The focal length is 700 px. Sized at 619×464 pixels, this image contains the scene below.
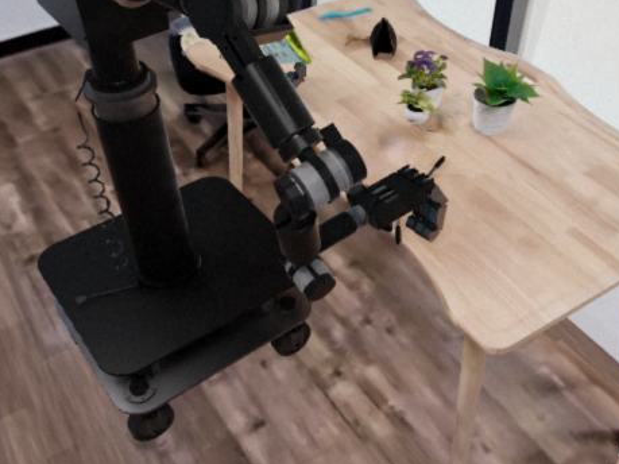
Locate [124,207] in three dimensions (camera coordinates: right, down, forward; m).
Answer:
(-0.462, -0.062, 1.777)

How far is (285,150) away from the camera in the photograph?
42.99 inches

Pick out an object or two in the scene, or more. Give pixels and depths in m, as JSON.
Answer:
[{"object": "purple flowers", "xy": [429, 74], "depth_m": 1.803}, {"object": "small pale green plant", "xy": [418, 108], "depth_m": 1.834}, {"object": "small black pouch", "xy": [386, 34], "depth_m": 2.055}, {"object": "green leafy plant", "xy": [503, 82], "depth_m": 1.760}]

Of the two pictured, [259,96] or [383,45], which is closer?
[259,96]

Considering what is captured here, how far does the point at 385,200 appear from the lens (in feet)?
4.59

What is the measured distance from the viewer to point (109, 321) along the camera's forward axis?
186.6cm

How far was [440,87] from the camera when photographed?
6.105ft

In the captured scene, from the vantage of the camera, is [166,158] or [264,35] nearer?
[264,35]

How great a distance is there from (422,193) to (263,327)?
2.721ft

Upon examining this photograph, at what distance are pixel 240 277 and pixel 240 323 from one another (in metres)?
0.18

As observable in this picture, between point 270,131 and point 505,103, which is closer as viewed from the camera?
point 270,131

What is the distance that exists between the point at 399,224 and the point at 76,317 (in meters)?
0.91

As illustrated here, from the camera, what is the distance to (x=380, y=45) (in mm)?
2066

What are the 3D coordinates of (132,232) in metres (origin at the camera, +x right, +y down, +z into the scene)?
(-0.456, 0.002, 1.836)

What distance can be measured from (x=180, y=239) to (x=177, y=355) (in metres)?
0.35

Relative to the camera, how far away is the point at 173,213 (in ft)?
5.96

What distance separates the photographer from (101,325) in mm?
1857

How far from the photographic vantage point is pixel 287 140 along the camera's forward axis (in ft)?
3.60
